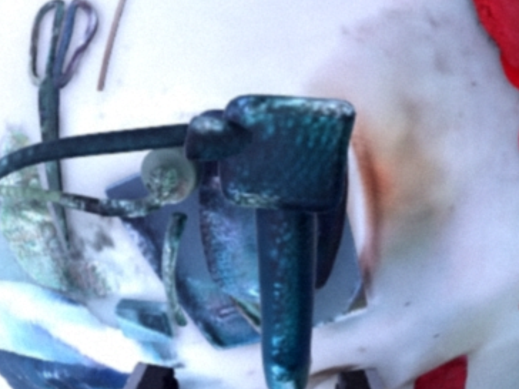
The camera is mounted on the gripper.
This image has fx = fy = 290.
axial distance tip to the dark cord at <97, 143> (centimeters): 2.4
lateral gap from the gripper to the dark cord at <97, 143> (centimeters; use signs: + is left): 6.1
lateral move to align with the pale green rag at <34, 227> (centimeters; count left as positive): 26.9
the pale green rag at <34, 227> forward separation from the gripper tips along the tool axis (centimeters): 16.0
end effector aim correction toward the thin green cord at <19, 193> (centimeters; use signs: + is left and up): (15.4, 6.4)
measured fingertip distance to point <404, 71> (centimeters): 25.2
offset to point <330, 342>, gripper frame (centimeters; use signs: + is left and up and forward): (-7.2, -14.7, 17.3)
